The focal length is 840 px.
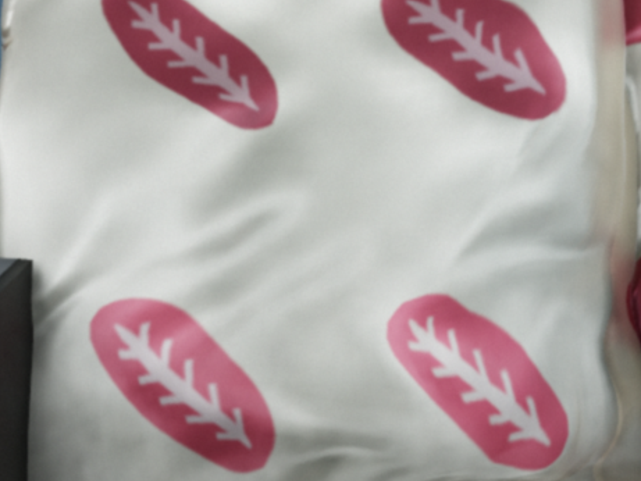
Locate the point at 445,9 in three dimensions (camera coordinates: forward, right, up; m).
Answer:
(0.091, 0.014, 0.025)

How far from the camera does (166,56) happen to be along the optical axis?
0.09 metres

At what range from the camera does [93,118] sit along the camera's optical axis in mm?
86

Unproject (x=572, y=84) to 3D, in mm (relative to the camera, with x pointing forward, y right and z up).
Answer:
(88, 26, 16)

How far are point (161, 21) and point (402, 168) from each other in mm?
30

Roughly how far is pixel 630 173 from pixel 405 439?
0.134 feet

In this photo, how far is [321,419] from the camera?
0.273 ft

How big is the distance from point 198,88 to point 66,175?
0.02 m

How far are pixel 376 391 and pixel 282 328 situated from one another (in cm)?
1.1

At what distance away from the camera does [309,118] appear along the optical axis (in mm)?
89

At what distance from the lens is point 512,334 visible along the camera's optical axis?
0.09 meters

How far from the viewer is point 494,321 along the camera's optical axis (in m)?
0.09

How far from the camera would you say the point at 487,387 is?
84 mm

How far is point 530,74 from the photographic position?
8.8 centimetres

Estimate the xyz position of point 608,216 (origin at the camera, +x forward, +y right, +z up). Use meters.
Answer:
(0.089, 0.031, 0.003)

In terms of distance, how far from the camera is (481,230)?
8.6 centimetres
